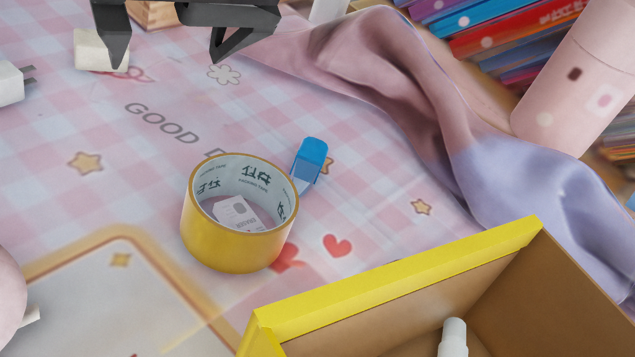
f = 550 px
the spot at (x=431, y=72) z distance from camera (centimetres)	55.3
the spot at (x=283, y=194) distance to camera (centimetres)	43.5
line length the white charger at (x=13, y=90) to the spot at (x=416, y=277) (centimetres)	36.0
distance from the spot at (x=431, y=72) to the yellow tape roll at (x=204, y=235) (centimetres)	29.5
the white charger at (x=13, y=90) vs the yellow tape roll at (x=204, y=235) depth delta (centimetres)	6.5
distant one of the spot at (x=570, y=352), the spot at (x=416, y=277)	spot at (x=570, y=352)
lens-to-spot at (x=488, y=321) distance (centimetres)	41.7
